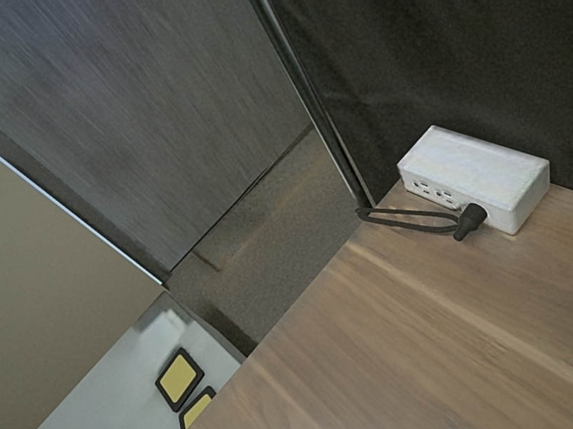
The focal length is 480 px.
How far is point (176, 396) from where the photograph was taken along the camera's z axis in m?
1.19

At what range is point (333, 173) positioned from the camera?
1889 mm

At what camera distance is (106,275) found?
1.67 meters

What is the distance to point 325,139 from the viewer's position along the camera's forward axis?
0.69 meters

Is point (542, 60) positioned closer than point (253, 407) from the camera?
Yes

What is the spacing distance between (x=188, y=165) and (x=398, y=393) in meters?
1.50

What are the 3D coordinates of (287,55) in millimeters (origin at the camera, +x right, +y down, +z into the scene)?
(2, -193, 580)

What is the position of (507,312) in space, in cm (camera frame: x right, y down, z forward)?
(20.4, 9.1, 43.4)

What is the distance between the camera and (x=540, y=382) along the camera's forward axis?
1.278 feet

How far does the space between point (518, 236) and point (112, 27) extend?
1376mm

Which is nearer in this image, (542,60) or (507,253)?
(542,60)

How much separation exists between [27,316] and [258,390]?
131.6cm

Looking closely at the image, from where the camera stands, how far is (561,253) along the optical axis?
0.44m

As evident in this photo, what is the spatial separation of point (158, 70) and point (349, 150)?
1104 millimetres

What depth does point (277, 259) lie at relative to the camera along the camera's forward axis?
5.742 ft

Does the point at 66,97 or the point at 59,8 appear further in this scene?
the point at 66,97

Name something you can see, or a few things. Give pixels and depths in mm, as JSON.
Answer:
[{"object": "white power outlet box", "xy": [462, 170], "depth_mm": 491}]

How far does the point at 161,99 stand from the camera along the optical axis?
64.87 inches
